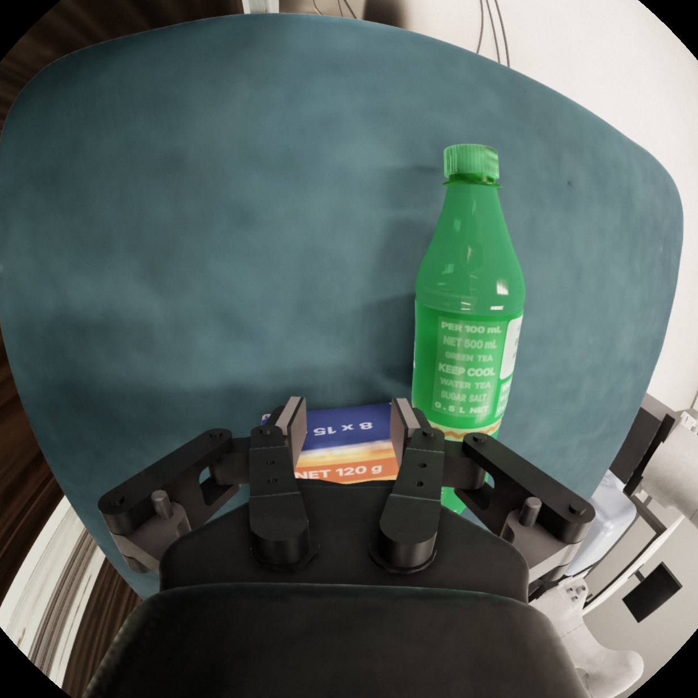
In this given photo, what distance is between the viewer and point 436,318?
0.476 feet

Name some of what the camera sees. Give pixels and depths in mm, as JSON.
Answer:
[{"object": "green plastic bottle", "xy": [457, 350], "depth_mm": 143}]

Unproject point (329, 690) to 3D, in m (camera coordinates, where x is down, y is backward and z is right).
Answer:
(0.026, -0.013, -0.001)

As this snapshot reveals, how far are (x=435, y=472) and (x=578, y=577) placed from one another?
935 mm

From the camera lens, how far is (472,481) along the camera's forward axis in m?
0.101

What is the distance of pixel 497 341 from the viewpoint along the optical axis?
137 millimetres

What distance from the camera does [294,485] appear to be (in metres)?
0.071

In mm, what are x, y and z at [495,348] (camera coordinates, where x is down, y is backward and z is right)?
(0, -139, 71)

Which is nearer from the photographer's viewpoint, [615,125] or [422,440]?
[422,440]

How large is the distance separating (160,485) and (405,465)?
0.070 m

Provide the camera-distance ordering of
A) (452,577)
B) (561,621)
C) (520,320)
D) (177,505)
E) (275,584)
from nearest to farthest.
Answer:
(275,584)
(452,577)
(177,505)
(520,320)
(561,621)

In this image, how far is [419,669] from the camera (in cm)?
1.5

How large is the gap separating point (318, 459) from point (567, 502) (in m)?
0.132

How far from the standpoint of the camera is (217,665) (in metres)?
0.014

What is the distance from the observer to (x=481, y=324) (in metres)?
0.134

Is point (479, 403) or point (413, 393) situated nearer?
point (479, 403)

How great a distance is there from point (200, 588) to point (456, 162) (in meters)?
0.169

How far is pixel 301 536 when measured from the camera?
52mm
